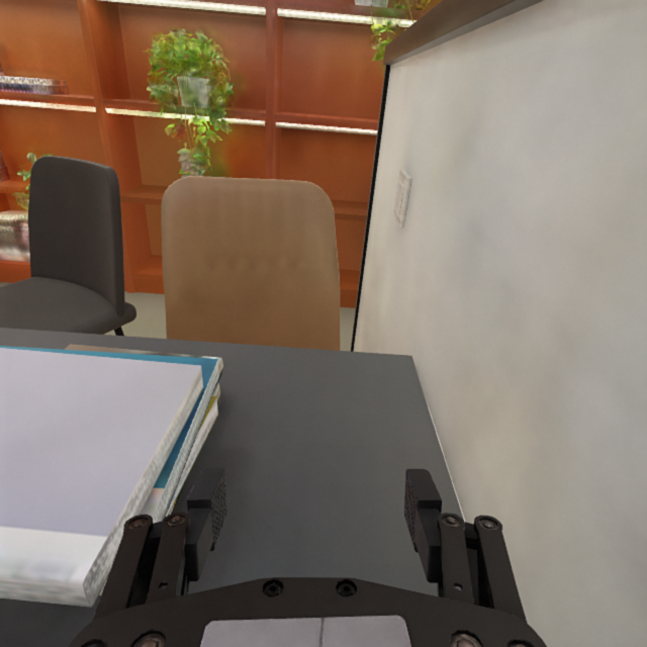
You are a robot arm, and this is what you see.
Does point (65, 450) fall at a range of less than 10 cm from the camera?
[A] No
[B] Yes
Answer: [A]
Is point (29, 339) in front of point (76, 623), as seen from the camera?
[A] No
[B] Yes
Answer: [A]
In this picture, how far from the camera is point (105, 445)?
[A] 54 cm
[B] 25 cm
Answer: [B]
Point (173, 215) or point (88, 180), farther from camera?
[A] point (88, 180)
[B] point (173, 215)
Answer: [A]
